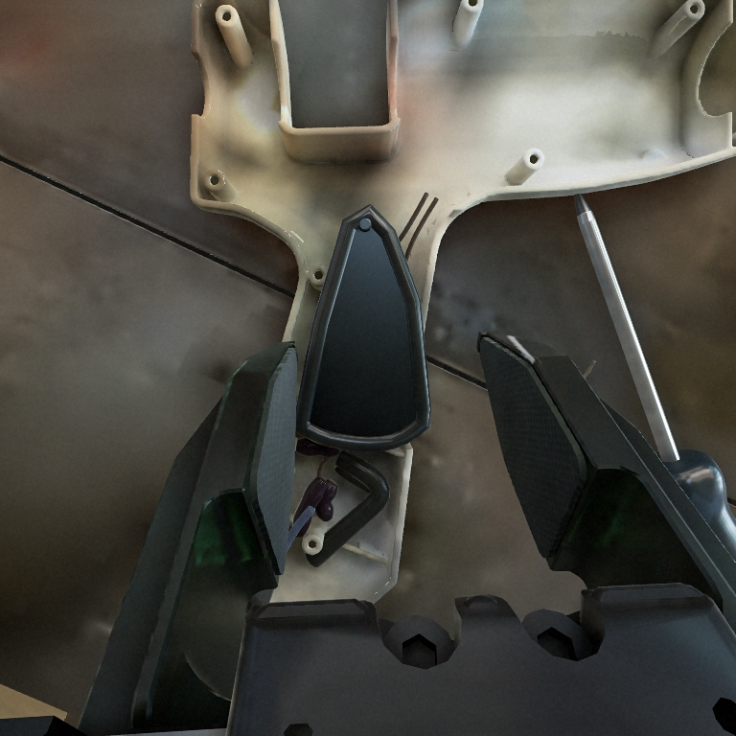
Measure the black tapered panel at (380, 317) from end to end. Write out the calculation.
Real size ≈ 5.5 cm
Edge pixels: (356, 451), (396, 234)
Apparent size = √((396 − 356)² + (451 − 234)²) = 221 px
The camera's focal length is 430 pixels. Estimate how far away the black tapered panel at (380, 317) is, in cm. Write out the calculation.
Depth = focal length × real size ÷ apparent size = 430 × 5.5 ÷ 221 = 10.7 cm
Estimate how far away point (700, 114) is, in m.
0.121
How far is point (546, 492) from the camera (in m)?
0.073
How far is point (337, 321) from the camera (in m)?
0.108
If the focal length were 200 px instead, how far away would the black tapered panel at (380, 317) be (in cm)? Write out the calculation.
Depth = focal length × real size ÷ apparent size = 200 × 5.5 ÷ 221 = 5.0 cm
